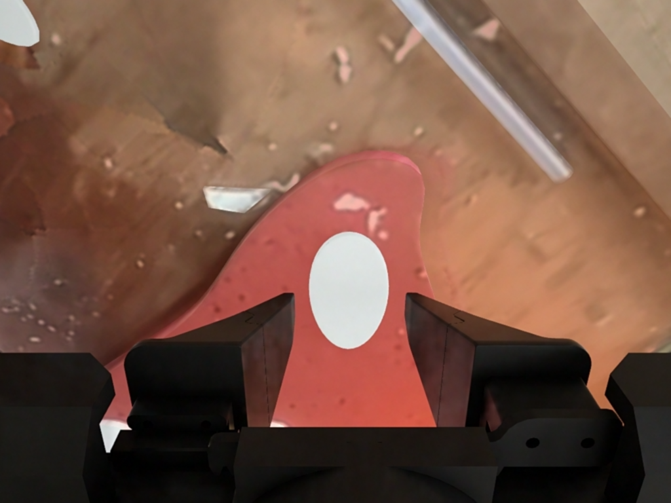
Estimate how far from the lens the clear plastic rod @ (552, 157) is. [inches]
7.9 in.
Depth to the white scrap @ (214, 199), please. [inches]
8.4 in.
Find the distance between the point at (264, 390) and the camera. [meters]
0.158 m.
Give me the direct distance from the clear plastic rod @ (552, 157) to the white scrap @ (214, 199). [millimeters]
128 mm.
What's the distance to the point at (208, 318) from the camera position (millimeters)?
227 mm.
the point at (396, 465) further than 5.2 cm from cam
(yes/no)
Yes.
